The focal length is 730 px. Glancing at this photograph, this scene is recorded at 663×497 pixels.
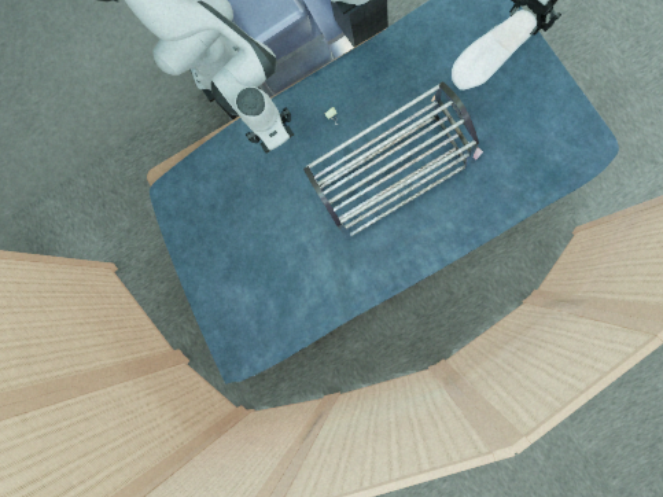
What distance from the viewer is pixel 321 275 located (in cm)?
222.5

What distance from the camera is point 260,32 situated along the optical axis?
2260 mm

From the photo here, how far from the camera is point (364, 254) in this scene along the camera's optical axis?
2.217 meters

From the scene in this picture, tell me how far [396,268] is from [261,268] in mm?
410

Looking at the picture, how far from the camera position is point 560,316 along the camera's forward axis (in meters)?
2.044

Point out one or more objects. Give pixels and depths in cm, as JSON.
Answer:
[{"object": "folding screen", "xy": [39, 422], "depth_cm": 170.5}, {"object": "shoe rack", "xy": [463, 116], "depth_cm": 180.0}, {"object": "white footwear", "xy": [468, 63], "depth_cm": 201.6}]

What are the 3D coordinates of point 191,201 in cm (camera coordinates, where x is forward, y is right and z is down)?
(227.6, -43.8, -14.8)

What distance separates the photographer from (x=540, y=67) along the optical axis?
2206 mm

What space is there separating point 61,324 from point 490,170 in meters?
1.381

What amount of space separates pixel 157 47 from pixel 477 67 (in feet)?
2.854

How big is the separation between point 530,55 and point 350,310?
0.944 metres

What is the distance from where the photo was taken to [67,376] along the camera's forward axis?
2.011m

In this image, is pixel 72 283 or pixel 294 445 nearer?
pixel 294 445

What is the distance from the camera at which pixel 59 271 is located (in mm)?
2515

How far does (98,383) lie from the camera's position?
7.017ft

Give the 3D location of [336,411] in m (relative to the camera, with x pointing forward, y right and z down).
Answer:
(2.430, 0.018, 0.535)

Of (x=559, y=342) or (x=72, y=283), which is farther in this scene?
(x=72, y=283)

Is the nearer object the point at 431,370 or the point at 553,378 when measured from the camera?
the point at 553,378
